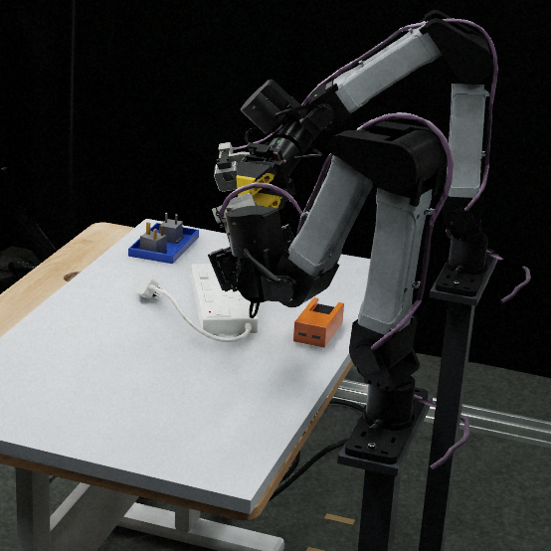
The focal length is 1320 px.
* **distance from camera to the spot at column 94, row 67:** 3.29 metres
* **the tray located at column 182, row 247 depth from viewpoint:** 2.31 metres
* **farther from lens, the orange box located at column 325, row 320 or the spot at column 211, row 460:** the orange box located at column 325, row 320
* **the spot at column 67, row 120/the white power strip located at column 222, row 305 farther from lens:** the spot at column 67, row 120
* **estimated depth of the spot at column 222, row 319:** 2.04 metres
* **viewer distance to the spot at column 336, row 384:** 1.97 metres
* **camera depth of the spot at column 112, row 7:** 3.23 metres
